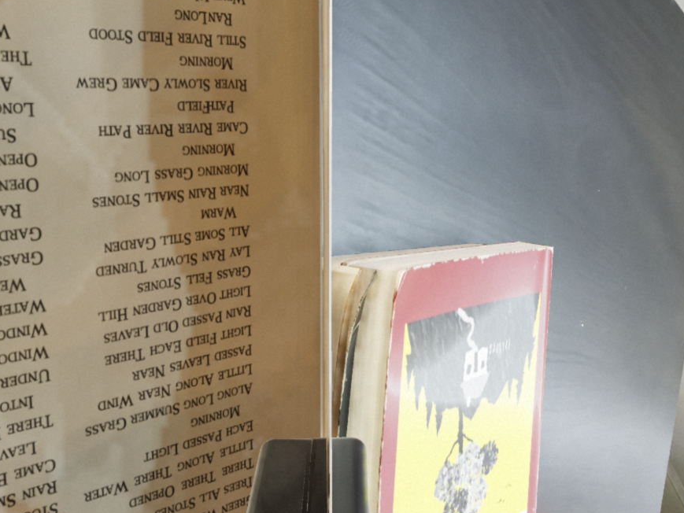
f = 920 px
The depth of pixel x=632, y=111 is 18.1 inches.
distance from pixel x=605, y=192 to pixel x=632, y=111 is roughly 1.9 inches
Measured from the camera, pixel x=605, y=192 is 17.5 inches away.
